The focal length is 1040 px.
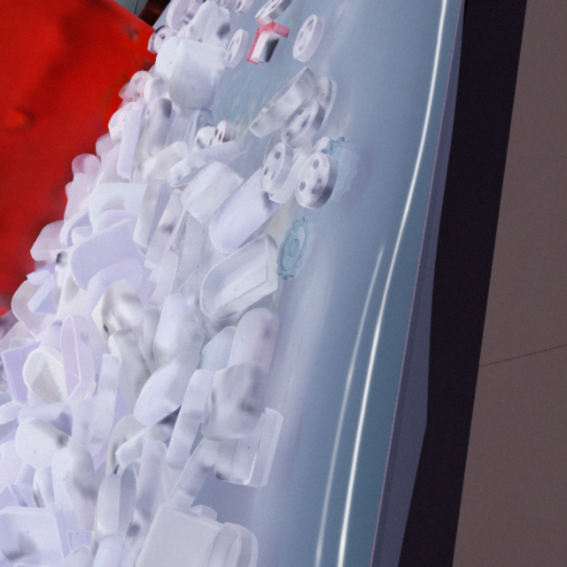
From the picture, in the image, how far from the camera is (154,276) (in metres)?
0.427

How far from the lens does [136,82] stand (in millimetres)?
570

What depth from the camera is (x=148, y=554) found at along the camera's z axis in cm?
30.8

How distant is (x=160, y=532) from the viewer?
310 mm

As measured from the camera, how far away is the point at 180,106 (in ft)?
1.566

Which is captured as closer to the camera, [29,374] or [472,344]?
[472,344]

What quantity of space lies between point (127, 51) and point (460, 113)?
1.157 feet

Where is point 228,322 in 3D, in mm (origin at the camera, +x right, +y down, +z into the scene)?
(-19, 14, 364)

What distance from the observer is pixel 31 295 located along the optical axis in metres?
0.533

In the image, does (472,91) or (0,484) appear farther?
(0,484)

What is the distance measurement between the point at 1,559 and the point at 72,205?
0.640ft

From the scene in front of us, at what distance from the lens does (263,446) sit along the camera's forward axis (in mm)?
295

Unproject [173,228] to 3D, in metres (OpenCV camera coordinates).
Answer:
(-0.044, -0.022, 0.411)

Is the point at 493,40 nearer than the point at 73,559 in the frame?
Yes

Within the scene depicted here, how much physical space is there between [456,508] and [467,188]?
87 millimetres

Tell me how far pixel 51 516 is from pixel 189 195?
128 mm

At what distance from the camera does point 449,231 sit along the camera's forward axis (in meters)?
0.279
